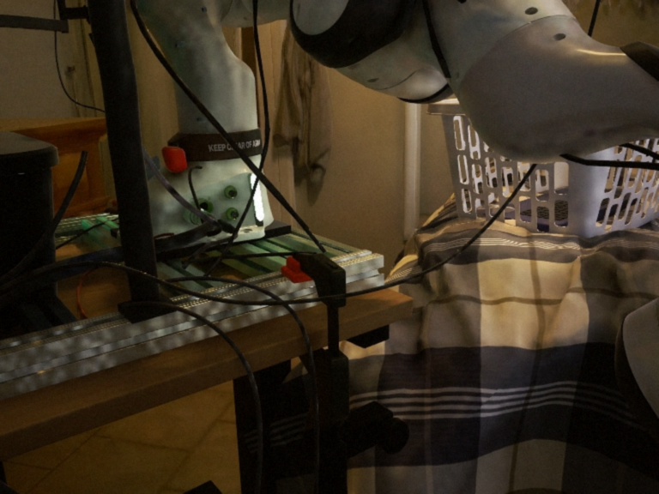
distance from camera to the cord at <260, 437> (metres) ... 0.548
the spot at pixel <565, 44> distance from viewpoint (metres) ... 0.428
the white basket at <588, 189> depth value (metres) ... 0.969
the spot at pixel <474, 405> compared to the spot at pixel <552, 203>, nearer ... spot at pixel <474, 405>
the spot at pixel <252, 456> or the spot at pixel <561, 379> in front ... spot at pixel <561, 379>
the spot at pixel <72, 125> depth from viewpoint (metres) ... 1.760
distance from the white basket at <588, 189> to the cord at <260, 437> (metres) ... 0.700
